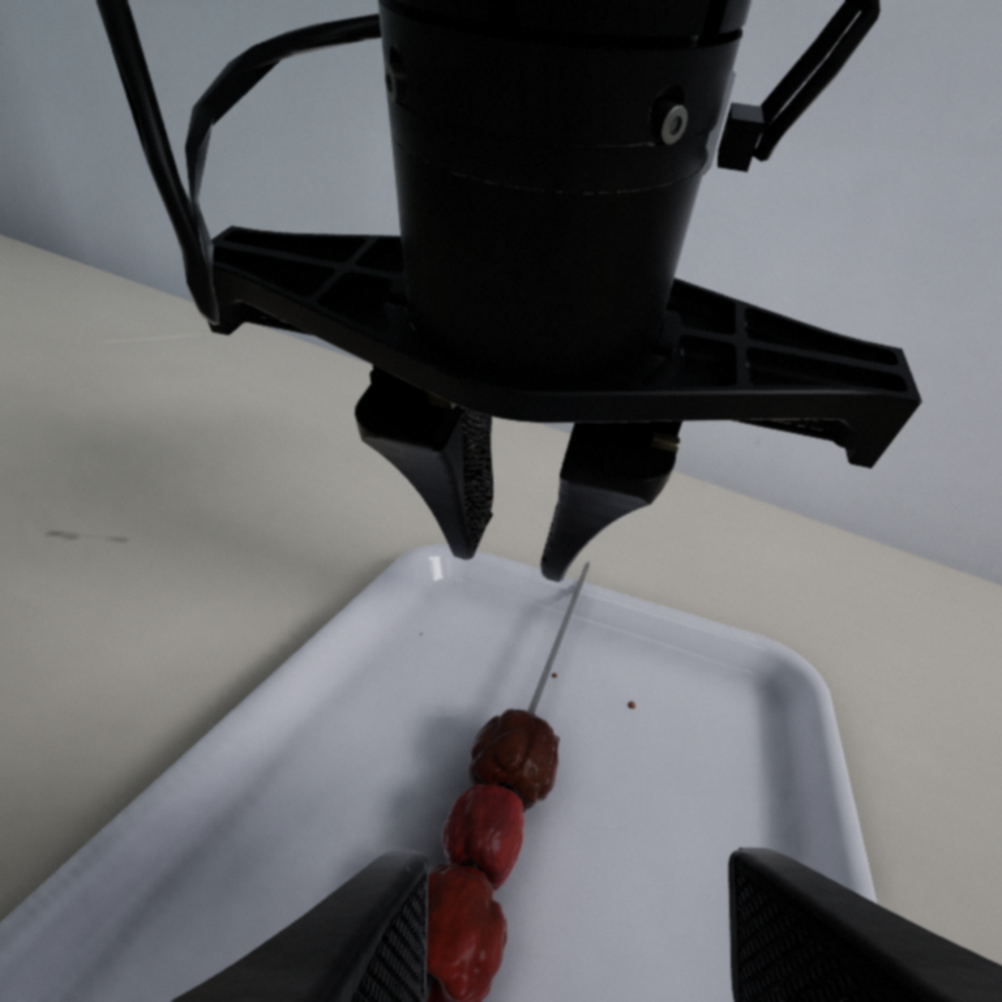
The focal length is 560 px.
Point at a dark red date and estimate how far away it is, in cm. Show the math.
Location: (527, 757)
Edge pixels: (476, 734), (555, 777)
Apparent size = sqrt((555 - 476)^2 + (777 - 734)^2) = 90 px
True size ≈ 2.7 cm
Distance from the camera = focal length * true size / apparent size = 560 * 2.7 / 90 = 16.8 cm
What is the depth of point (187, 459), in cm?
36.4
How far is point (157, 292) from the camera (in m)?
0.842
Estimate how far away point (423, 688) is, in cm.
21.4
